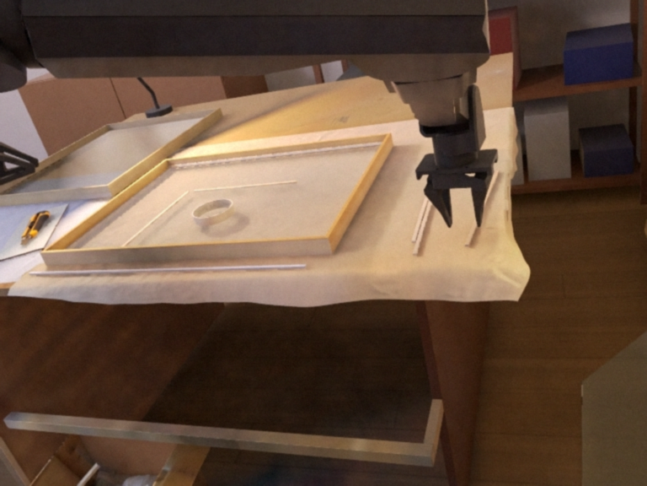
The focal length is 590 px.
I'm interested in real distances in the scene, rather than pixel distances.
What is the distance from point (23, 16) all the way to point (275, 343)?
1895 millimetres

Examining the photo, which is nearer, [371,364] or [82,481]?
[82,481]

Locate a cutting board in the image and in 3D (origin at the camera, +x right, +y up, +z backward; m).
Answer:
[15,245], at (-0.661, -0.006, -1.278)

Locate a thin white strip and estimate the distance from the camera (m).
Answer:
(79, 272), 1.079 m

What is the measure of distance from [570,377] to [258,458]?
3.091ft

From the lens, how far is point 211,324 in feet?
7.965

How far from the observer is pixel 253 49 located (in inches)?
16.89

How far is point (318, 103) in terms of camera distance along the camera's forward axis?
1789 mm

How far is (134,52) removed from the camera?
41.9 centimetres

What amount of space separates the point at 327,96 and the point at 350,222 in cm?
92.1

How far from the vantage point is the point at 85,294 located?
1028mm

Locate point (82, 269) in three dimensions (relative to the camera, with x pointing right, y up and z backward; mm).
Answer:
(-443, -49, -1096)

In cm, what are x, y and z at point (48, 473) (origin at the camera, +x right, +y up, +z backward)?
(-71.8, -60.2, -155.4)

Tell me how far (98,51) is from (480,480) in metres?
1.421

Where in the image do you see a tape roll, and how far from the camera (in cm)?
[212, 203], 117.9 cm

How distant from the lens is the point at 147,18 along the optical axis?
0.404 m

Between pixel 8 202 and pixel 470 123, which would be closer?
pixel 470 123

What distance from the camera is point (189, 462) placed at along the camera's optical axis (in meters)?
1.469

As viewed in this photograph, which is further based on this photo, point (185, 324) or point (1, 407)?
point (185, 324)

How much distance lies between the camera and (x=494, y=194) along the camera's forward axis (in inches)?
38.83
